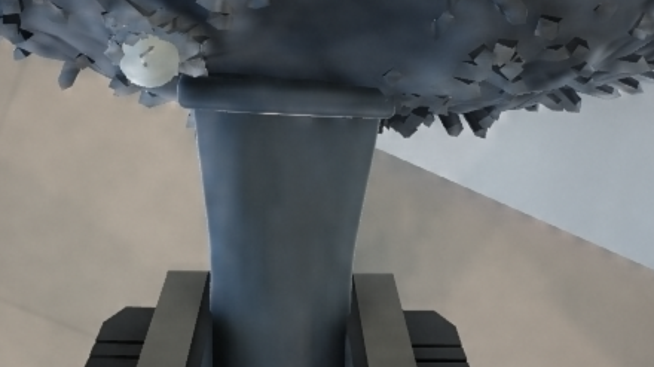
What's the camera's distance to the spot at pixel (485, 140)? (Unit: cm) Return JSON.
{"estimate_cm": 24}

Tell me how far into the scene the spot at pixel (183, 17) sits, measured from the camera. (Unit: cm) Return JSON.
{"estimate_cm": 12}

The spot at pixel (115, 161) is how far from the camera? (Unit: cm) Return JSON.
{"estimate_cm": 116}

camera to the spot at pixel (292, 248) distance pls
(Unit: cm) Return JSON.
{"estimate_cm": 14}

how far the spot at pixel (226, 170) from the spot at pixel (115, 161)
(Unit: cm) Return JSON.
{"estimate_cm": 104}

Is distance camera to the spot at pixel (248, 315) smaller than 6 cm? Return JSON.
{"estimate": false}

